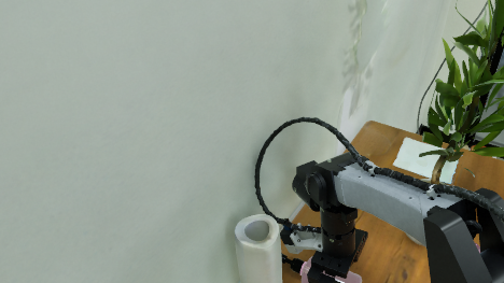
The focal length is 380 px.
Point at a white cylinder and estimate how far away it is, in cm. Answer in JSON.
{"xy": [253, 274], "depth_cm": 63.9}
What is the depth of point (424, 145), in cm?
114.0
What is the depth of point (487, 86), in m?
0.658
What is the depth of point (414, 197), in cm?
44.5
